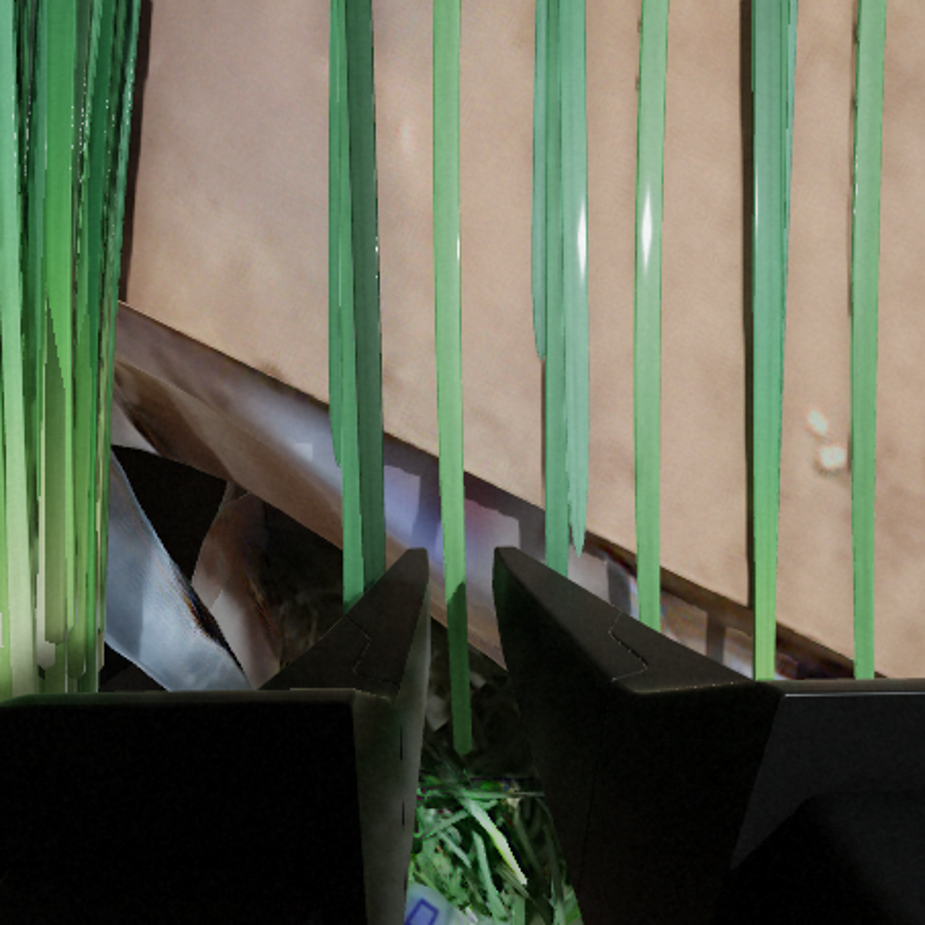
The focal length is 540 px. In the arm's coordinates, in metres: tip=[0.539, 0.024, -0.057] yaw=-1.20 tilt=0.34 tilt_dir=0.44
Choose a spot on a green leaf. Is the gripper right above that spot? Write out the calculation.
Green leaf: at (452, 450)
Going straight down, the gripper lands at: (457, 566)
Offset right in the image ≈ -0.001 m
Offset up in the image ≈ 0.025 m
Image right, in the arm's axes = (cos(yaw), sin(yaw)) = (cos(-1.20), sin(-1.20)) = (0.362, -0.932)
Image up, in the arm's axes = (-sin(yaw), cos(yaw)) = (0.932, 0.362)
Move = offset right × image right + offset up × image up = -0.001 × (0.362, -0.932) + 0.025 × (0.932, 0.362) = (0.023, 0.010) m
Target = tip + move = (0.539, 0.024) + (0.023, 0.010) = (0.562, 0.034) m
Length of the move = √(0.023² + 0.010²) = 0.025 m
Lined up (within 0.02 m)? 0.025 ≥ 0.02, so no
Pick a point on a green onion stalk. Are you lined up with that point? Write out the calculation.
Green onion stalk: at (570, 393)
Going straight down, the gripper lands at: (457, 566)
Offset right in the image ≈ 0.024 m
Offset up in the image ≈ 0.037 m
Image right, in the arm's axes = (cos(yaw), sin(yaw)) = (cos(-1.20), sin(-1.20)) = (0.362, -0.932)
Image up, in the arm's axes = (-sin(yaw), cos(yaw)) = (0.932, 0.362)
Move = offset right × image right + offset up × image up = 0.024 × (0.362, -0.932) + 0.037 × (0.932, 0.362) = (0.043, -0.009) m
Target = tip + move = (0.539, 0.024) + (0.043, -0.009) = (0.582, 0.015) m
Length of the move = √(0.043² + (-0.009)²) = 0.044 m
Lined up (within 0.02 m)? 0.044 ≥ 0.02, so no
